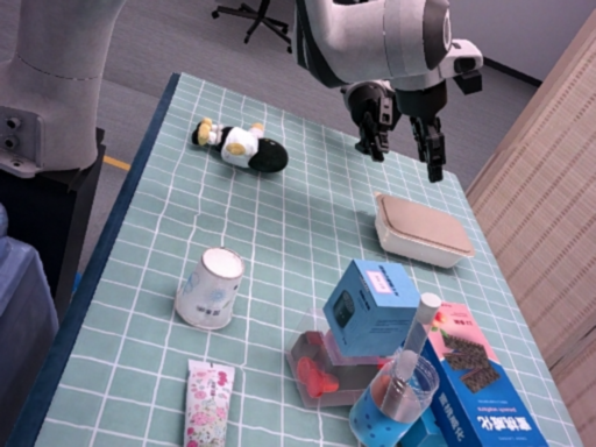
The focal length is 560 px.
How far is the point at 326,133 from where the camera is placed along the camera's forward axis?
4.208 feet

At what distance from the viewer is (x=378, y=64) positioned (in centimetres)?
68.5

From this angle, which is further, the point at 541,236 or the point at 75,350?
the point at 541,236

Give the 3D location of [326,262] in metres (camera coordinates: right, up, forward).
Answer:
(0.045, -0.062, 0.891)

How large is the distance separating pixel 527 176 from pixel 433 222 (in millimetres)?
606

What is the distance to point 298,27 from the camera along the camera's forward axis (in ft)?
3.56

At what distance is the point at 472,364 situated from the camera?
671 mm

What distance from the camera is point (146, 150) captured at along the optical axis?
944mm

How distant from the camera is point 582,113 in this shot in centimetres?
137.1

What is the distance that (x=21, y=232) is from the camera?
837 millimetres

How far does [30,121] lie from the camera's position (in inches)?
28.91

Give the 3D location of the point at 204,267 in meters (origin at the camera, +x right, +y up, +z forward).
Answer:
(-0.109, -0.051, 0.651)

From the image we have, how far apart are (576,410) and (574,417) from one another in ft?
0.06

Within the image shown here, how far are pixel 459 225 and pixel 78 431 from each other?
2.472 ft

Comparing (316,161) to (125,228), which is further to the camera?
(316,161)

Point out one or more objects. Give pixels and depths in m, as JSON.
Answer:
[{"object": "white capped tube", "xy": [414, 333], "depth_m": 0.564}, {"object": "white paper cup", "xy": [215, 282], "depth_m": 0.650}, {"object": "small blue box", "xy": [375, 302], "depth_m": 0.582}, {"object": "round container", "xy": [370, 425], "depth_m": 0.625}, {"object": "floral squeeze tube", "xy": [206, 396], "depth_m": 0.589}, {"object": "penguin plush toy", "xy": [261, 155], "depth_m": 0.986}]

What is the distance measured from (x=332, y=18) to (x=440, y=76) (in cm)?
19.6

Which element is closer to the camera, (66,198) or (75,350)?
(75,350)
